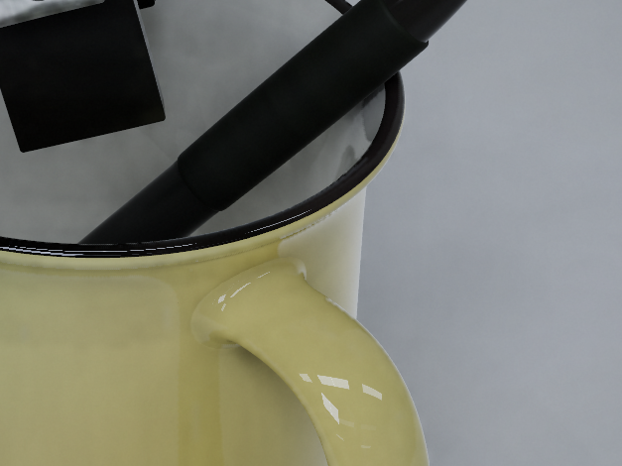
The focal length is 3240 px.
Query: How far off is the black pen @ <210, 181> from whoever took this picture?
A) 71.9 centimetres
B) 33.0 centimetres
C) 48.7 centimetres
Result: C)
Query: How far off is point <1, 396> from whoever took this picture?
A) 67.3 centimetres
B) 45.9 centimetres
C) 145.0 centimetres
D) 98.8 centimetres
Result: B)
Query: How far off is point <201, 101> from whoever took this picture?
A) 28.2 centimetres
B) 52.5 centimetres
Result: B)
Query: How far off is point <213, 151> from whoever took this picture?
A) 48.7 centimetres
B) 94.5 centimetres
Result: A)
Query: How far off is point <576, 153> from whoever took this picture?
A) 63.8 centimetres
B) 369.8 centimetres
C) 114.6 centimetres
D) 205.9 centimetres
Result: A)
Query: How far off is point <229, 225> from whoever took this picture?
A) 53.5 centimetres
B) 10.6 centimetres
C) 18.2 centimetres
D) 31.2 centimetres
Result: A)
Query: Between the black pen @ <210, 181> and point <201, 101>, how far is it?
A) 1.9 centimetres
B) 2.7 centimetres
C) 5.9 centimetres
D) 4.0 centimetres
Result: D)
